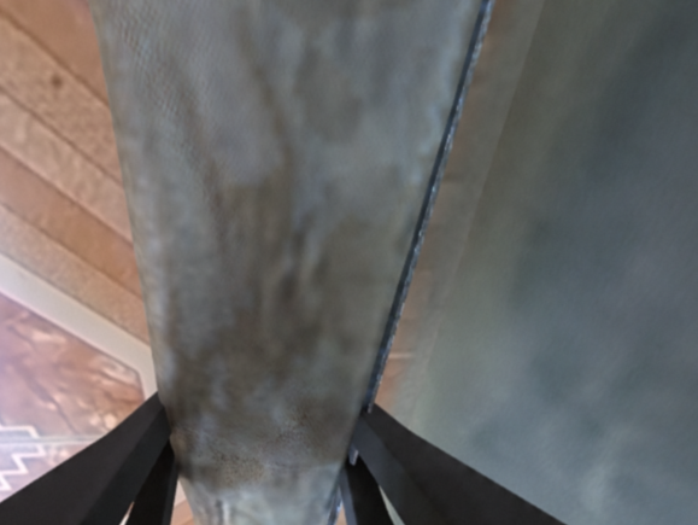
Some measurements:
Q: Does the grey block at (305, 94) or pixel (502, 443) sit farther from the camera?
A) the grey block at (305, 94) B) pixel (502, 443)
A: B
Q: Measure the straight-line distance from the grey block at (305, 94) to pixel (539, 378).
A) 286mm B) 138mm C) 593mm
A: B
Q: Next: pixel (493, 264) or pixel (646, 157), which is closer to the camera?
A) pixel (646, 157) B) pixel (493, 264)
A: A
